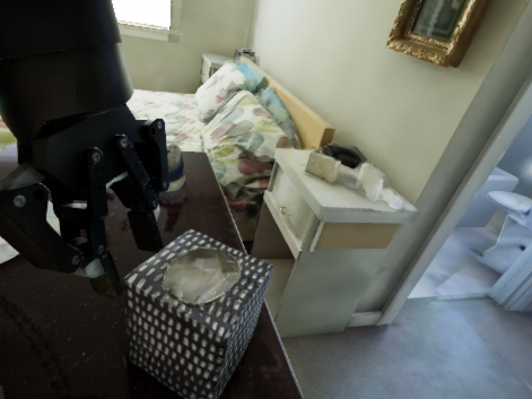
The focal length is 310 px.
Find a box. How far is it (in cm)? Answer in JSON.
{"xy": [177, 287], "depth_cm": 29.9}
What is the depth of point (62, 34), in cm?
14.2
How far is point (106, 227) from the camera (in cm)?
55.3
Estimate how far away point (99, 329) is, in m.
0.390
